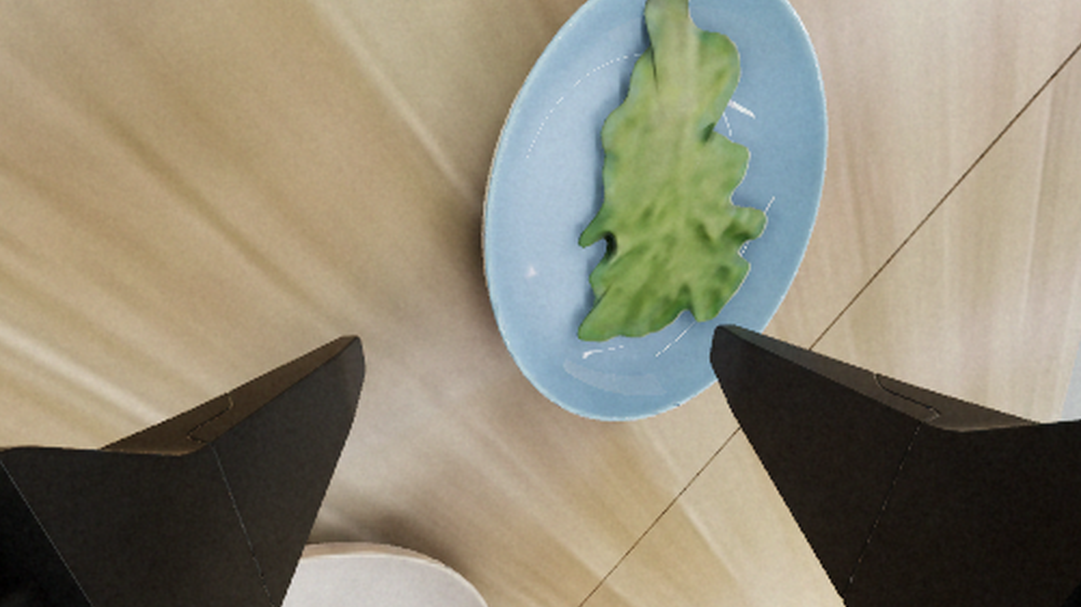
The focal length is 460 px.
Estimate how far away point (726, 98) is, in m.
0.212
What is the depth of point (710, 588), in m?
0.410
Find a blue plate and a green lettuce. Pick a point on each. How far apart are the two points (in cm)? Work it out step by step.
Blue plate: at (555, 299), depth ≈ 21.9 cm
Green lettuce: at (674, 217), depth ≈ 21.9 cm
Offset in the image plane ≈ 6.9 cm
Depth offset = 21.9 - 21.9 = 0.0 cm
Straight-line distance = √(offset in the image plane² + depth offset²) = √(6.9² + 0.0²) = 6.9 cm
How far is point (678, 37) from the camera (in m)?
0.191
